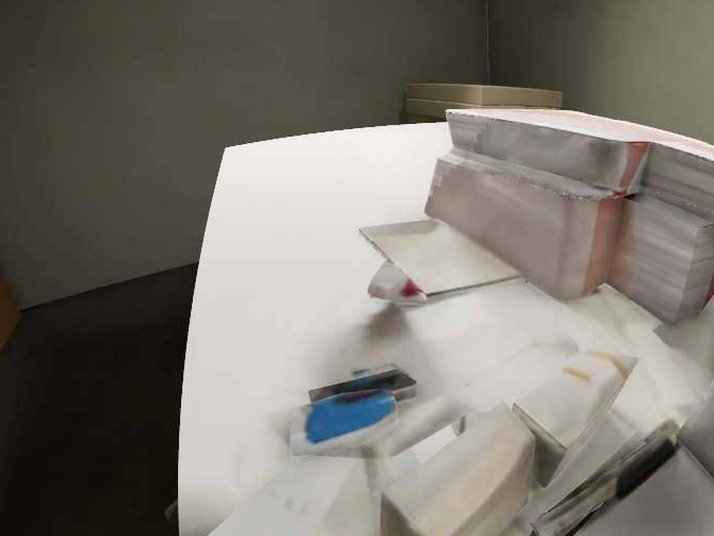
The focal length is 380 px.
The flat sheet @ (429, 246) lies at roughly 38 centimetres from the camera.
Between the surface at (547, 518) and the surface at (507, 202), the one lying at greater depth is the surface at (507, 202).
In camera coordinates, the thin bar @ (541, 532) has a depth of 12 centimetres.
